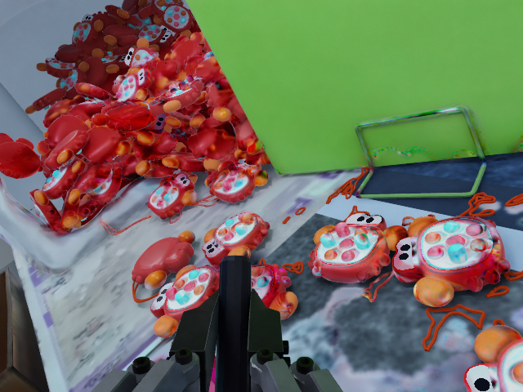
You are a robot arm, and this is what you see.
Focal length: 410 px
finger alignment to the metal wire stand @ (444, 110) (cm) = 23 to the right; 7 up
the metal wire stand depth along approach from the jaw tips (cm) = 31
